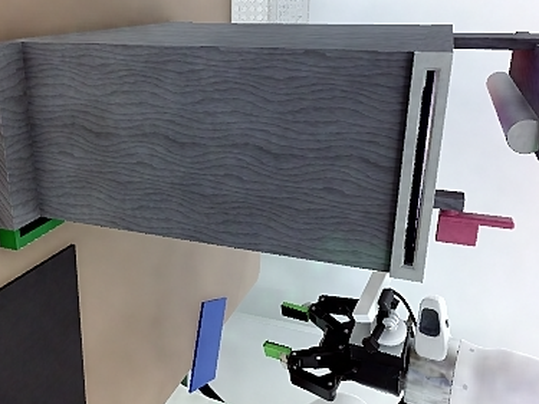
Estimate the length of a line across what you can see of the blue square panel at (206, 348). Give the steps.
Real span ≈ 14.0 cm
Opposite edges: (201, 386), (214, 299)
Apparent span = √((214 - 201)² + (386 - 299)²) = 88 px
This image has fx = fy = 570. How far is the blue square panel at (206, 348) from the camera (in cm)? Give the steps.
Depth = focal length × real span / apparent span = 570 × 14.0 / 88 = 90.7 cm
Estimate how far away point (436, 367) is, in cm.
63.6
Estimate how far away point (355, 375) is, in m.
0.687
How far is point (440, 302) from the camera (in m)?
0.657
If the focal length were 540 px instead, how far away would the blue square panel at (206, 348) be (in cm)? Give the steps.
Depth = focal length × real span / apparent span = 540 × 14.0 / 88 = 85.9 cm
